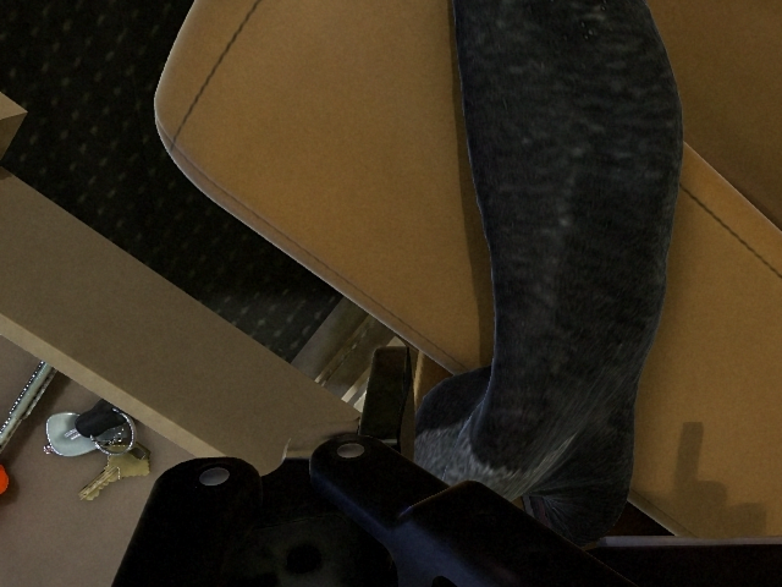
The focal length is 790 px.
Q1. Tool tip moves 10 centimeters along its heading. Still short of the keys afterwards?
A1. yes

Q2. How far in front of the tool tip does the orange screwdriver sit along the gripper's axis, ignoring sideways offset? Tell me briefly.
A2. 20.1 centimeters forward.

Q3. what in-plane offset gets the end effector aligned with the orange screwdriver in the wrist cam view
Tell me briefly.
A3. Shift 26.8 centimeters left and 13.3 centimeters down.

Q4. Is the spot at (x=532, y=16) less than 20 centimeters from the gripper's fingertips?
A4. yes

Q5. Robot self-check: advance 4 centimeters in gripper direction; still short of the spot at (x=769, y=272)?
A5. yes

Q6. Looking at the image, is the keys situated on the gripper's left or right? Tell me briefly.
A6. Left, no doubt.

